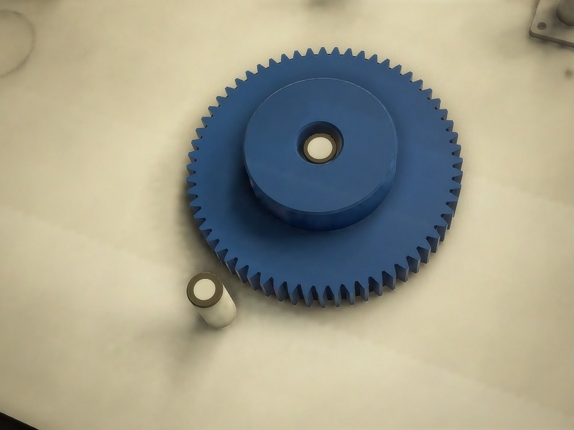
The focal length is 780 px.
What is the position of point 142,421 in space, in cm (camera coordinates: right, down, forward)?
(-3.1, 4.5, 16.9)

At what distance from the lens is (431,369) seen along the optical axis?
0.167m

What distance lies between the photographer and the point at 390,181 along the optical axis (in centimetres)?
16.9

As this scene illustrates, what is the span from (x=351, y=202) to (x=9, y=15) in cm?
11.8

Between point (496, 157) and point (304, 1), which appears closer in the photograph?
point (496, 157)

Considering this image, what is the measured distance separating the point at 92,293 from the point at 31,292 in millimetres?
15

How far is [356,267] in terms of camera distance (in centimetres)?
16.7

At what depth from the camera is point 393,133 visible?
168 millimetres

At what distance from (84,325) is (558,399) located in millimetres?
105

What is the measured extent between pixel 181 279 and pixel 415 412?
60 mm

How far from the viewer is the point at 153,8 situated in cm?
21.2

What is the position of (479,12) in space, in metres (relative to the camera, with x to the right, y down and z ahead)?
(0.049, -0.052, 0.200)

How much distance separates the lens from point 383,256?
0.168m

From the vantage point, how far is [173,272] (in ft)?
0.595

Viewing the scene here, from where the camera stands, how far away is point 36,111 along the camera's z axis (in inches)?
7.98

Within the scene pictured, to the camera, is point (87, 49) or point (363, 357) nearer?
point (363, 357)
